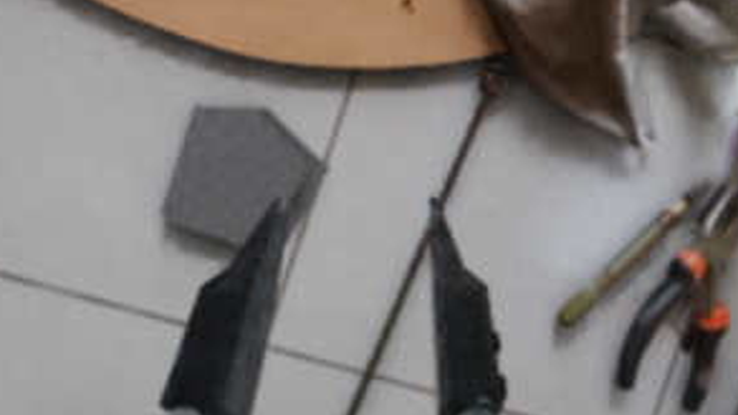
finger-to-black orange pliers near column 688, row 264 gap ... 302 mm.
